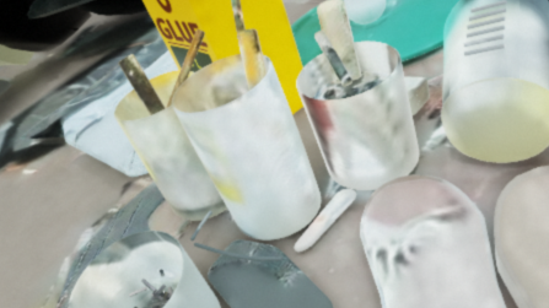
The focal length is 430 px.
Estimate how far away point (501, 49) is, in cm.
29.0
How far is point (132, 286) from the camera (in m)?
0.328
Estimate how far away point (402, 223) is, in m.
0.257
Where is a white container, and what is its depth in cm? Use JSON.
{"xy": [506, 114], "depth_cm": 27.1}
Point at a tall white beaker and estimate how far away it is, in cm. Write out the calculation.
Position in the image: (270, 157)
Endpoints: (194, 147), (287, 103)
Apparent span = √((287 - 194)² + (147 - 103)²) = 103 px
True span ≈ 7.0 cm
Distance = focal length · true span / apparent span = 430 · 7.0 / 103 = 29.2 cm
